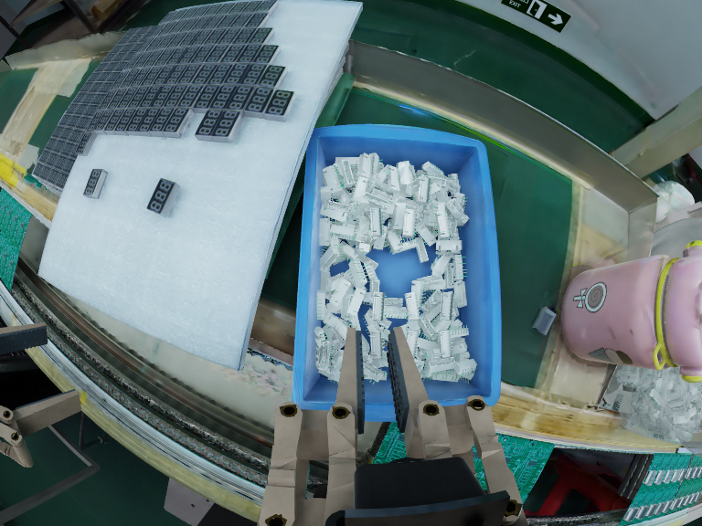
closer one? the point at (482, 1) / the point at (172, 315)
=> Depth-wise, of the point at (482, 1) and the point at (172, 315), the nearer is the point at (172, 315).
What's the range from the camera to the pink water bottle at (604, 298)?
=> The pink water bottle at (604, 298) appears at a camera distance of 17.8 cm.
Which of the point at (502, 424) and the white foam sheet at (195, 271) is the camera farther from?
=> Of the pair the point at (502, 424) and the white foam sheet at (195, 271), the one farther out is the point at (502, 424).
Determine the additional camera distance of the point at (278, 248) over the point at (679, 312).
=> How much farther the point at (278, 248) is than the point at (679, 312) from the camera: 14.0 cm.
Give me the depth of the point at (444, 14).
=> The point at (444, 14) has a depth from the camera of 121.4 cm.
How far is the point at (158, 53) from me, looking through this camera?
=> Judging by eye, the point at (158, 53) is 19.6 cm from the camera.
